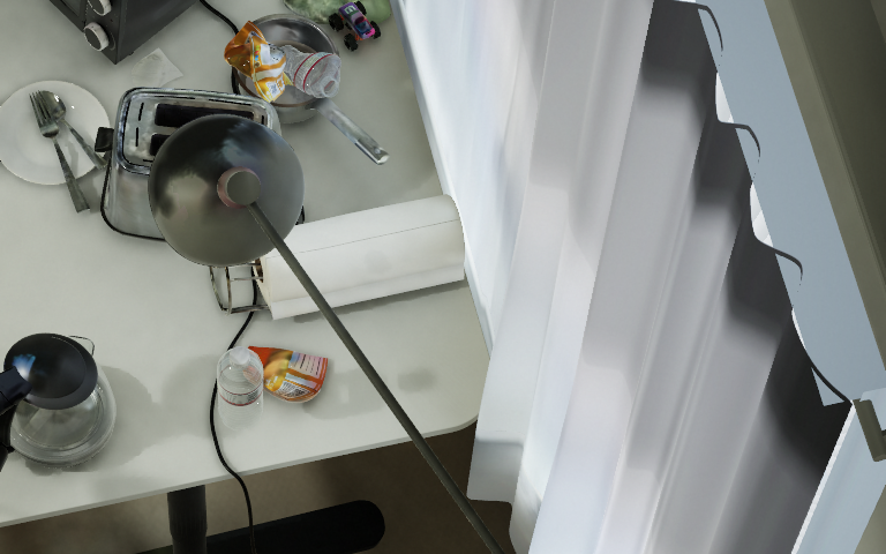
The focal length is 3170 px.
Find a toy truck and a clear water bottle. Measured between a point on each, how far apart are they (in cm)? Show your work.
Toy truck: pixel (354, 20), depth ~ 467.8 cm
Clear water bottle: pixel (246, 402), depth ~ 433.8 cm
Offset in the image plane ~ 56.7 cm
Depth offset = 467.8 - 433.8 = 34.0 cm
Distance = sqrt(offset in the image plane**2 + depth offset**2) = sqrt(56.7**2 + 34.0**2) = 66.1 cm
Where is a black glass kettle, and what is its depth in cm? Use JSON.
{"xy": [64, 388], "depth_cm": 422.1}
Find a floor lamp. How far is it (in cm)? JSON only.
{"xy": [220, 164], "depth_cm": 391.6}
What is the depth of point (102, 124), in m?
4.620
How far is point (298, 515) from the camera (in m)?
5.153
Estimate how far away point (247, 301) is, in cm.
452.3
